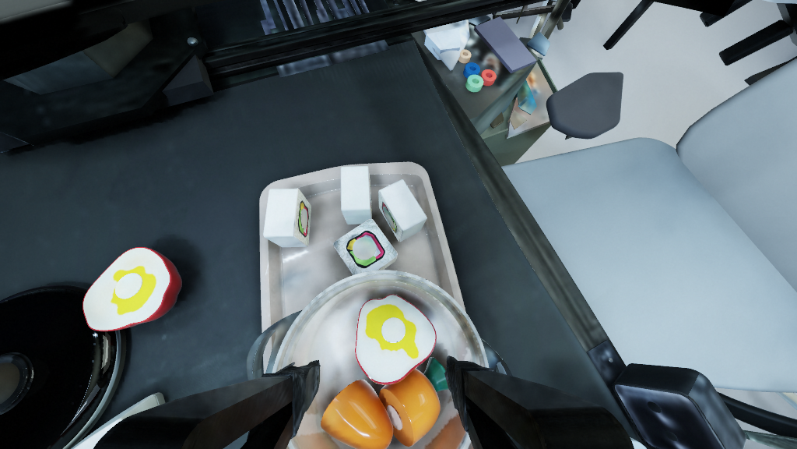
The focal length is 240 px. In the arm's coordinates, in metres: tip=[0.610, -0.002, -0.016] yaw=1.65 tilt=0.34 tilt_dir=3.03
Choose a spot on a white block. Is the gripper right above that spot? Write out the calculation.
White block: pixel (379, 255)
Where the gripper would land: (383, 356)
Error right in the picture ~ -0.004 m
Error up in the picture ~ 0.067 m
Picture right, in the arm's axes = (cos(yaw), sin(yaw)) = (cos(1.65), sin(1.65)) = (-0.079, 0.997)
Picture up, in the arm's axes = (-sin(yaw), cos(yaw)) = (-0.997, -0.079)
Move = error right * picture right + error up * picture up = -0.004 * (-0.079, 0.997) + 0.067 * (-0.997, -0.079) = (-0.066, -0.009) m
Goal = tip + move = (0.610, -0.002) + (-0.066, -0.009) = (0.544, -0.011) m
Length of the move = sqrt((-0.066)**2 + (-0.009)**2) = 0.067 m
Lined up (within 0.02 m)? 0.067 >= 0.02, so no
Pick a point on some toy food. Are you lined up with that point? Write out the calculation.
Toy food: pixel (143, 292)
Where the gripper would land: (383, 356)
Error right in the picture ~ -0.163 m
Error up in the picture ~ 0.039 m
Picture right, in the arm's axes = (cos(yaw), sin(yaw)) = (cos(1.65), sin(1.65)) = (-0.079, 0.997)
Picture up, in the arm's axes = (-sin(yaw), cos(yaw)) = (-0.997, -0.079)
Move = error right * picture right + error up * picture up = -0.163 * (-0.079, 0.997) + 0.039 * (-0.997, -0.079) = (-0.026, -0.166) m
Goal = tip + move = (0.610, -0.002) + (-0.026, -0.166) = (0.584, -0.168) m
Length of the move = sqrt((-0.026)**2 + (-0.166)**2) = 0.168 m
Lined up (within 0.02 m)? 0.168 >= 0.02, so no
